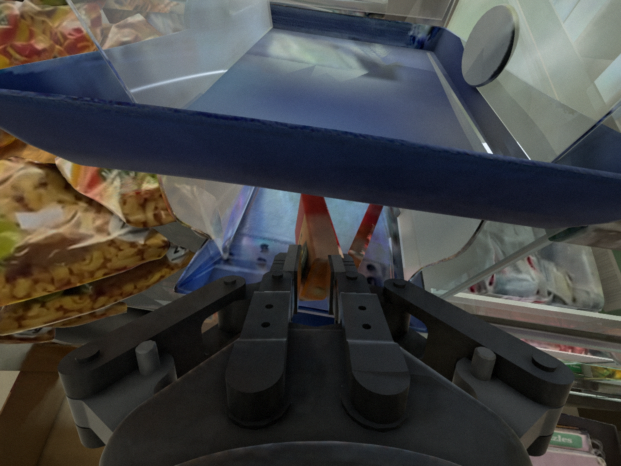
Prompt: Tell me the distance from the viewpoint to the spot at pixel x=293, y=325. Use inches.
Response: 3.5 inches

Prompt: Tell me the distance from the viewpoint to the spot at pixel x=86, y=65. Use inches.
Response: 3.2 inches

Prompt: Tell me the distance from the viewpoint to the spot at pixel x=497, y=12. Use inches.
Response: 5.4 inches

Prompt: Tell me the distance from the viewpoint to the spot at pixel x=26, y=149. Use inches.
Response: 9.3 inches

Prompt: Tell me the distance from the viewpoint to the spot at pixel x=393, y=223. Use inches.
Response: 10.4 inches

